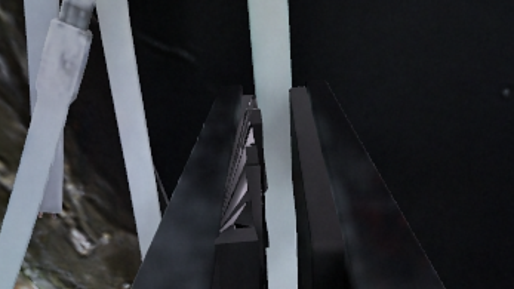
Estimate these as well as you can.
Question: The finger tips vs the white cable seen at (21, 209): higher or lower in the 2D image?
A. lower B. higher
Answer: B. higher

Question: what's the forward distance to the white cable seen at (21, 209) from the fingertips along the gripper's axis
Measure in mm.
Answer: 8 millimetres

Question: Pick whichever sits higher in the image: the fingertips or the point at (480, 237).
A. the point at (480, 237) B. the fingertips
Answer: B. the fingertips

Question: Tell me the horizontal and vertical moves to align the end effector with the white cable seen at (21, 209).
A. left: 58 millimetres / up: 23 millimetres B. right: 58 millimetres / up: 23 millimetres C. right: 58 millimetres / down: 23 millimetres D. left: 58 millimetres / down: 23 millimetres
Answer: D. left: 58 millimetres / down: 23 millimetres

